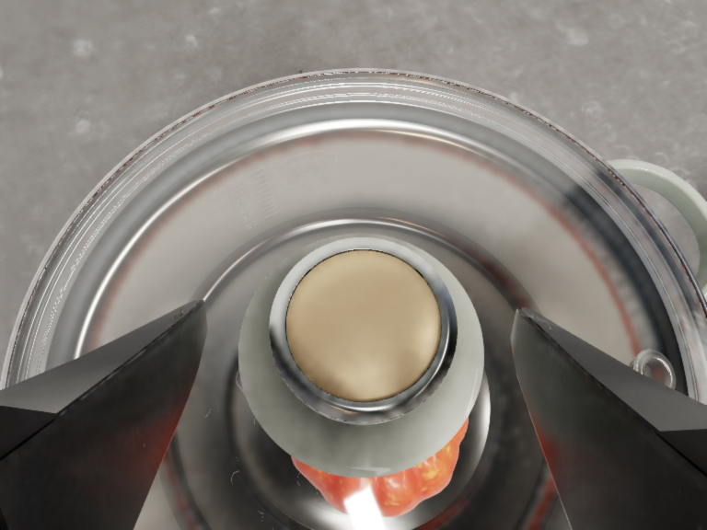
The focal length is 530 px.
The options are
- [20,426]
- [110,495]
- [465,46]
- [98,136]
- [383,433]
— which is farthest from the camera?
[465,46]

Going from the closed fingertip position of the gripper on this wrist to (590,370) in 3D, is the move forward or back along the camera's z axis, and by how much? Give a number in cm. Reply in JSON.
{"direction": "back", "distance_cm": 3.8}

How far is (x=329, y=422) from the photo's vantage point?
0.141 metres

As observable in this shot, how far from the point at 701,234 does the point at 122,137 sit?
1.131ft

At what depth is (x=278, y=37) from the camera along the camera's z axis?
395mm

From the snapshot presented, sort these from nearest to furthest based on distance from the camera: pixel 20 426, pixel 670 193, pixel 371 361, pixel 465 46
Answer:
pixel 20 426 → pixel 371 361 → pixel 670 193 → pixel 465 46

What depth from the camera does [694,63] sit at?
0.387 m

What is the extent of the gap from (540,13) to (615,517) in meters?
0.405

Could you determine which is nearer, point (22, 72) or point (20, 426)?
point (20, 426)

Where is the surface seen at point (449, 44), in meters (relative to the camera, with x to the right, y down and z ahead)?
(0.072, -0.164, 0.393)

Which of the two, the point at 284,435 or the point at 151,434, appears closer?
the point at 151,434

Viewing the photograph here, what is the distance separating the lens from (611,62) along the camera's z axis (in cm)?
38.7

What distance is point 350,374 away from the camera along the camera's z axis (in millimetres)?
119

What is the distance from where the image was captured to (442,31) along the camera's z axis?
0.397 meters

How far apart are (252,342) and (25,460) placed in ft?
0.261

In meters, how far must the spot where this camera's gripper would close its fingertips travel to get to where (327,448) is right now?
0.035

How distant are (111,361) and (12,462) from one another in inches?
1.11

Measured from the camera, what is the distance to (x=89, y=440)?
0.085 m

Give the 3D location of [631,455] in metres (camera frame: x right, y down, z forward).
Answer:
(0.044, 0.030, 0.083)

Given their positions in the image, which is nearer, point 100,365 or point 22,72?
point 100,365

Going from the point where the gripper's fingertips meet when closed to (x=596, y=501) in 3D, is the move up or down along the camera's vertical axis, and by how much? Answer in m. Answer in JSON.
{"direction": "down", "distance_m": 0.026}

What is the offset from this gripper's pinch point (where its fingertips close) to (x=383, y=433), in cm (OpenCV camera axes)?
(0.7, 3.0, 0.5)

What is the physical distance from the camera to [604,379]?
0.093 m

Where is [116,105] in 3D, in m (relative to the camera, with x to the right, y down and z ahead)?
(-0.168, -0.113, 0.374)

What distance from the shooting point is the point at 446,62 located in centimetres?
38.7

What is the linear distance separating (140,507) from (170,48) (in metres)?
0.368
